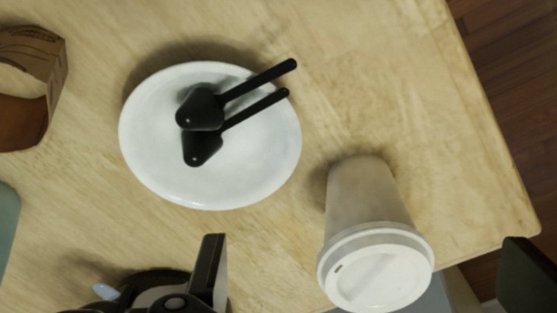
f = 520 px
[request] The brown coffee sleeve at (33, 48): lateral and vertical shift needed to align the TCP? I need it in meters.
[reply] Move the gripper 0.188 m to the left and 0.051 m up.
[request] What left-right shift would put the TCP in line with the white lid at (374, 268)? I need it in meters.
[reply] It's 0.044 m to the right.
[request] How far must the fingertips go to be at the black scoop at (204, 109)? I need it in meters.
[reply] The gap is 0.235 m.
[request] Is it point (331, 190) or point (248, 240) that's closer to the gripper fingers?
[reply] Point (331, 190), it's closer.
